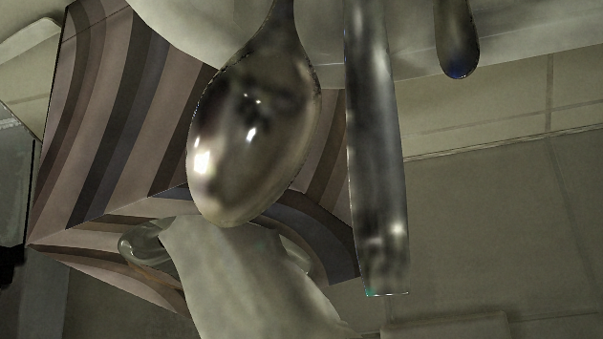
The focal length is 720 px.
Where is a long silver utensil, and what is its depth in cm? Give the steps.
Pixel: (381, 253)
Endpoints: (345, 90), (394, 86)
Size in pixels = √((394 - 345)² + (90 - 86)²) = 49 px
Actual size ≈ 1.4 cm
Depth = focal length · actual size / size in pixels = 720 · 1.4 / 49 = 20.6 cm
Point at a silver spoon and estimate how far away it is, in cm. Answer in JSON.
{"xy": [261, 158], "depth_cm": 20.9}
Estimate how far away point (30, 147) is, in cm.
45.5
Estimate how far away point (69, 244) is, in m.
0.276
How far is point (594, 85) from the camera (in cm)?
41.0
